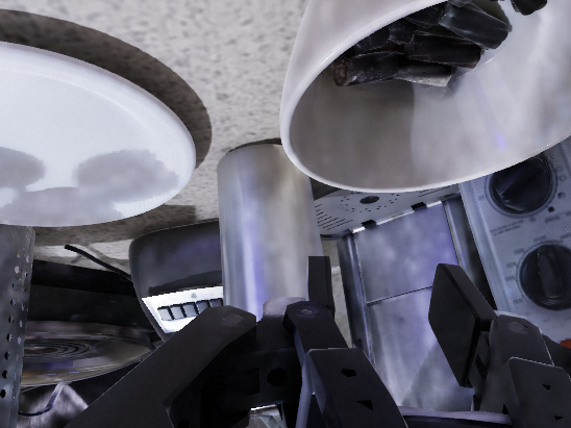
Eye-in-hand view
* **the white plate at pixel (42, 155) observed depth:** 0.367 metres
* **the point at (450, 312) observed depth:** 0.151 metres
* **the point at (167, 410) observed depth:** 0.089 metres
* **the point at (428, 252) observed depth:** 0.470 metres
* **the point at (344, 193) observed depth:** 0.439 metres
